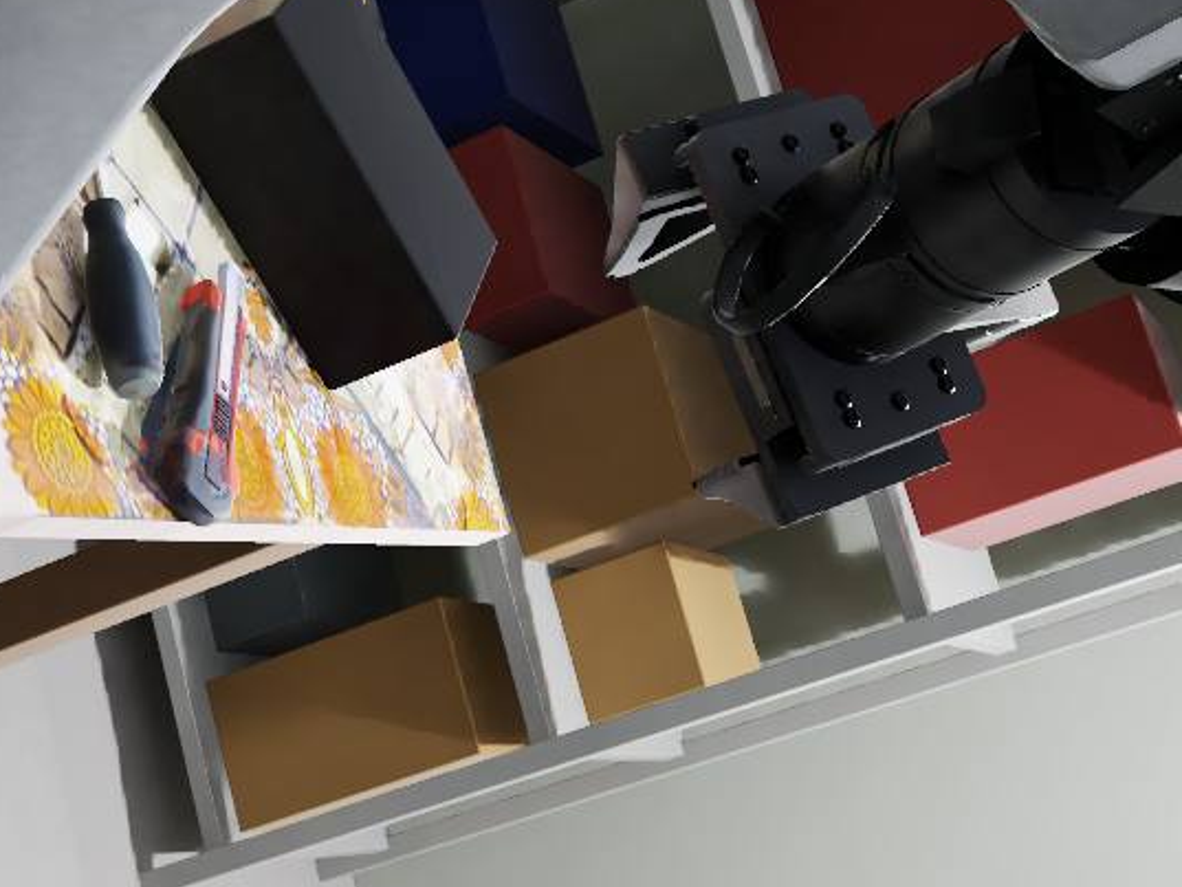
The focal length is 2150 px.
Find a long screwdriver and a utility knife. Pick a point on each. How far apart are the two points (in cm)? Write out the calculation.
Long screwdriver: pixel (111, 291), depth ≈ 97.5 cm
Utility knife: pixel (190, 472), depth ≈ 98.6 cm
Offset across the image ≈ 8.9 cm
Depth offset = 98.6 - 97.5 = 1.1 cm
Distance = √(offset across the image² + depth offset²) = √(8.9² + 1.1²) = 9.0 cm
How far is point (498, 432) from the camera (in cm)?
238.6
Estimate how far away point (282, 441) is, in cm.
112.1
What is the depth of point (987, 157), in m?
0.521
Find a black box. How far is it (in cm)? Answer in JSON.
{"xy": [313, 100], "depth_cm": 110.0}
